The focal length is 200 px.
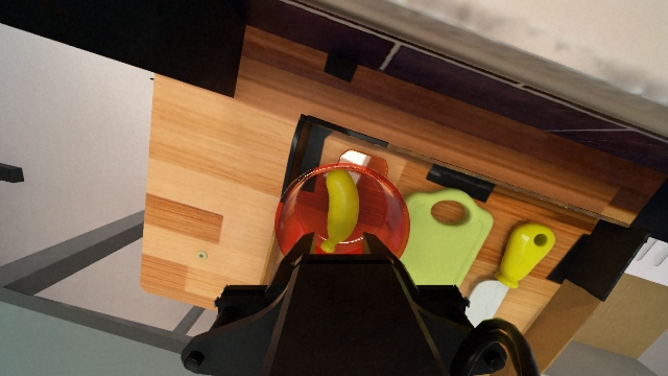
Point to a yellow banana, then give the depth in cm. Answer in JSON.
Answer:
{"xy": [348, 215], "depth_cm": 15.0}

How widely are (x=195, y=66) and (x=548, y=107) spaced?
19.4 cm

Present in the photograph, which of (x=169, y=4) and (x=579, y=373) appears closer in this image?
(x=169, y=4)

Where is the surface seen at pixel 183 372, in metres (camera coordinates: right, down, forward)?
(-0.165, 0.201, 0.220)

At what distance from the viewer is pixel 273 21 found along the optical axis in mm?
122

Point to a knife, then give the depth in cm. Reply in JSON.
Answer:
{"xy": [532, 250], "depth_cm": 16.5}

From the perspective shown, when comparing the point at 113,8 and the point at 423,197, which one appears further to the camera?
the point at 423,197

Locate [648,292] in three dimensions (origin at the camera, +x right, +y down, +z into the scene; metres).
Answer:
(0.484, 0.161, 0.310)

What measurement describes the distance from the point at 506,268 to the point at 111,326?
1.299ft

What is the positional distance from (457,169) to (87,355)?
1.347 ft

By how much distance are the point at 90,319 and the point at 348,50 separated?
1.178 ft

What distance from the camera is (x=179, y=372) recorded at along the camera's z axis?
0.220 m

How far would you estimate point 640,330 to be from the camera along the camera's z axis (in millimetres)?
329

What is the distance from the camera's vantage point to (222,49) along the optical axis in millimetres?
123

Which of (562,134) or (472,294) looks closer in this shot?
(562,134)

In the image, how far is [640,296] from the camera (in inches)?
12.26

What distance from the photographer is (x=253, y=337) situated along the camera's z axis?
6.2 centimetres

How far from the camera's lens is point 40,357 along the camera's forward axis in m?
0.220

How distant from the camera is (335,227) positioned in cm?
15.4
